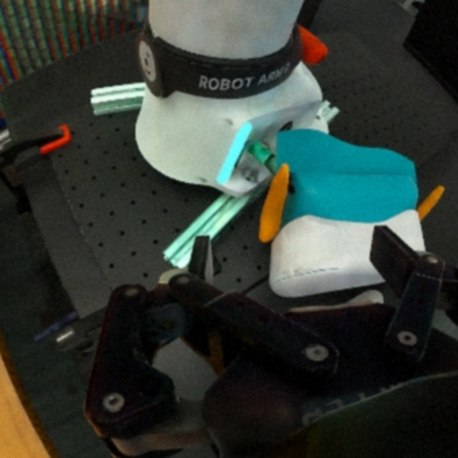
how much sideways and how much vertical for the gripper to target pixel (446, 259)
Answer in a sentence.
The offset is 282 millimetres to the right and 130 millimetres down.
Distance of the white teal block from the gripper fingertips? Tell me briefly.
My estimate: 118 millimetres.
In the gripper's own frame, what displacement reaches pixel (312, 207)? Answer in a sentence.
Move 36 millimetres to the right, 16 millimetres down and 87 millimetres forward.
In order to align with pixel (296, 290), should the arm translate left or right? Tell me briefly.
Right, no doubt.
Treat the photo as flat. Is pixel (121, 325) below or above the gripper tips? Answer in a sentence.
Pixel (121, 325) appears below the gripper tips in the photo.
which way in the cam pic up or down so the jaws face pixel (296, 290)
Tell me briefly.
Camera frame says down.
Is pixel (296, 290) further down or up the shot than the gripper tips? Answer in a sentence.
Pixel (296, 290) is further down in the shot.
